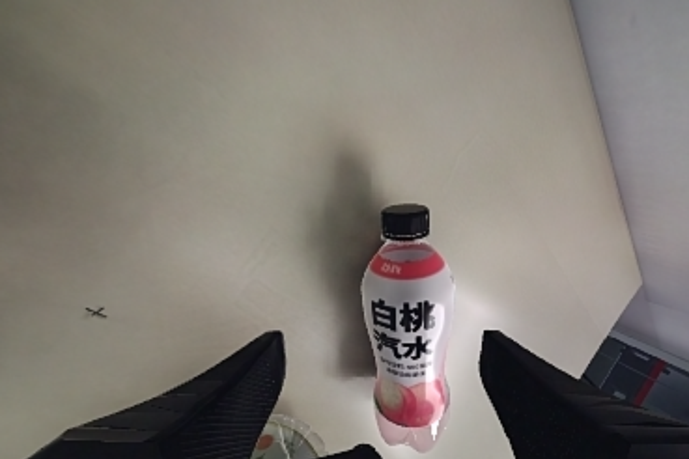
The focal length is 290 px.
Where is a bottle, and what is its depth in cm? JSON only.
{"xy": [400, 314], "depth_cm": 17.9}
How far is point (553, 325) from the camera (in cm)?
44.1
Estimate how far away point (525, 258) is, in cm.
34.2
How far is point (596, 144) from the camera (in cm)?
34.0
